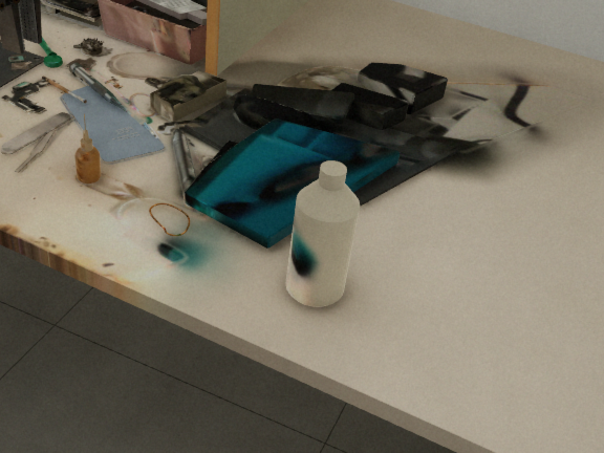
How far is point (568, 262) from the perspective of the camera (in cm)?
80.5

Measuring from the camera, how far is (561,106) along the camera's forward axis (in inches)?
41.68

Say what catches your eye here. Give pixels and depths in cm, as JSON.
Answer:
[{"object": "blue sheet", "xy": [120, 125], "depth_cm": 90.7}, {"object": "white bottle", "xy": [316, 234], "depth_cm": 66.4}]

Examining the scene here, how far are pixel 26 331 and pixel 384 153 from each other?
1020 millimetres

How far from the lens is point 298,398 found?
1.555 meters

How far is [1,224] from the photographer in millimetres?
760

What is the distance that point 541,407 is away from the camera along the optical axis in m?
0.655

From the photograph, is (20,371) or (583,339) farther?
(20,371)

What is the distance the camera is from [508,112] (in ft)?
3.379

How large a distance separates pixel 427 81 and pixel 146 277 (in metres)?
0.471

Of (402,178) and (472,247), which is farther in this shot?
(402,178)

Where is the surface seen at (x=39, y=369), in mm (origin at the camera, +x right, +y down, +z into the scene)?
(-502, 274, 1547)

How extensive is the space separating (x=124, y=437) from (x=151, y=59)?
0.734 metres

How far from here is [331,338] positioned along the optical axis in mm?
691

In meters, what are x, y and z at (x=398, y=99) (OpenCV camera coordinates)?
(0.118, -0.155, 0.971)

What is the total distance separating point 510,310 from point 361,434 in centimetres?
82.9

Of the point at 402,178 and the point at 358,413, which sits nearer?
the point at 402,178

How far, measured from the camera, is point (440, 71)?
3.601 ft
